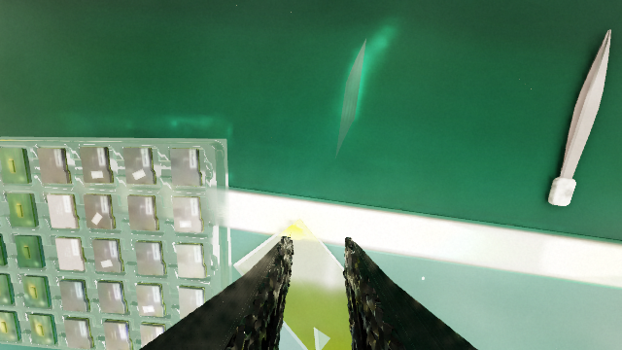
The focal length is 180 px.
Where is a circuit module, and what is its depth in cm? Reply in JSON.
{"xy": [71, 245], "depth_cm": 16.3}
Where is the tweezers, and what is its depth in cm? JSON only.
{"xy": [595, 80], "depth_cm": 12.6}
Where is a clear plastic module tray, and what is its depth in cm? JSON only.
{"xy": [217, 222], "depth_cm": 15.2}
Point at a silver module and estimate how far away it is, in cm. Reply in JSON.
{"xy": [191, 266], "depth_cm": 15.7}
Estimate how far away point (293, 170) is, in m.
0.15
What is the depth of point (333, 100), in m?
0.15
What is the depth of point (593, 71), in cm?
12.9
